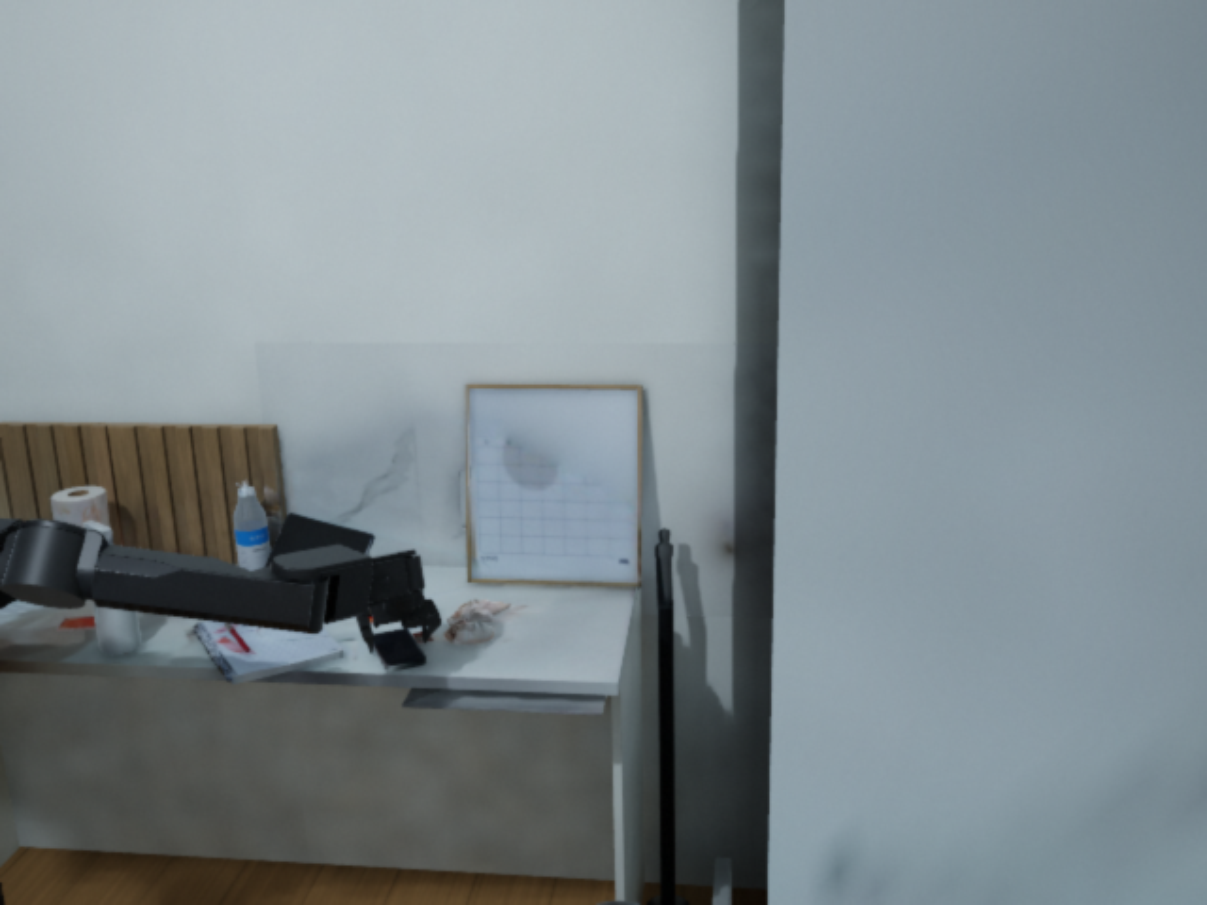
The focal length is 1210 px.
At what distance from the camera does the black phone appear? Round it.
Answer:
7ft, roughly.
